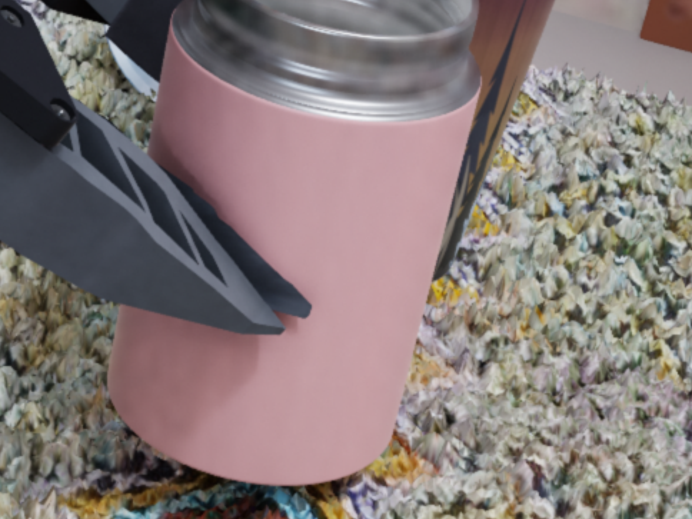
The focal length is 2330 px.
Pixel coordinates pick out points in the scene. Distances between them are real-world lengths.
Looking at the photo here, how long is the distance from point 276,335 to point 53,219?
5.8cm

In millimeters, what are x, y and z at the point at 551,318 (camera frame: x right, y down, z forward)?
(55, 16, 620)

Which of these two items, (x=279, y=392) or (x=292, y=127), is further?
(x=279, y=392)

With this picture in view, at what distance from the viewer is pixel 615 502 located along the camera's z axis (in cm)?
55.1

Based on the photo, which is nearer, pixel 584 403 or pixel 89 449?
pixel 89 449

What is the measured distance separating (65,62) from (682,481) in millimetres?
242

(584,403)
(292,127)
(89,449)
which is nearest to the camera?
(292,127)

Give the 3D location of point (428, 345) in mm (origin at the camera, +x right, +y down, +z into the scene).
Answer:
(21, 22, 598)

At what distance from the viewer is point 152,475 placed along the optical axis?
1.738ft

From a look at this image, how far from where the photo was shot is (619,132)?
73.4cm

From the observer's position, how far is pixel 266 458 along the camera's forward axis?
0.499m

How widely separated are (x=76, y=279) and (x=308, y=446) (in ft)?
0.232

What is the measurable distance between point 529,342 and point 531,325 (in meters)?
0.013

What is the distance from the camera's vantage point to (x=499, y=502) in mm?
543

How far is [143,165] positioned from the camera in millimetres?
464

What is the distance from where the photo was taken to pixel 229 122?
46.6 centimetres

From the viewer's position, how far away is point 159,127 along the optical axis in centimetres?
48.6

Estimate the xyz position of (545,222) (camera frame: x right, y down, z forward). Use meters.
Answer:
(0.057, -0.011, 0.669)

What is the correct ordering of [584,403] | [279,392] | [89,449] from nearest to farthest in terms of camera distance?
[279,392], [89,449], [584,403]

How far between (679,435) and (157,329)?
15.9 cm

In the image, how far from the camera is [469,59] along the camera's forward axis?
0.493 m

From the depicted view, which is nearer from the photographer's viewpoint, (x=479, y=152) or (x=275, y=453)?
(x=275, y=453)

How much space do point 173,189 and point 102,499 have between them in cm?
8.6
